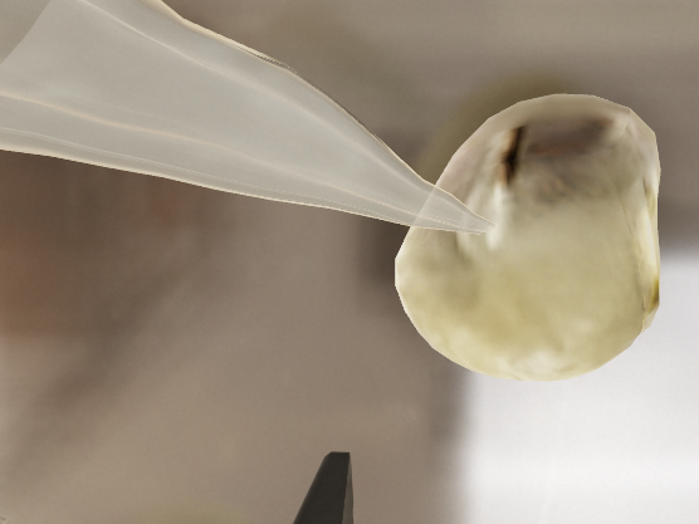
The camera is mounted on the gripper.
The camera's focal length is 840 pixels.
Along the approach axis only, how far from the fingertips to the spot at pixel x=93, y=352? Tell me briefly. 77 millimetres along the approach axis.
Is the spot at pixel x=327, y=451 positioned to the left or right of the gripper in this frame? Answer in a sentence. The answer is left.
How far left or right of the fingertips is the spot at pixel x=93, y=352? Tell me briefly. Estimate: 99 millimetres left.
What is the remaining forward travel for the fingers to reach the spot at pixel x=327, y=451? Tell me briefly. Approx. 65 millimetres.
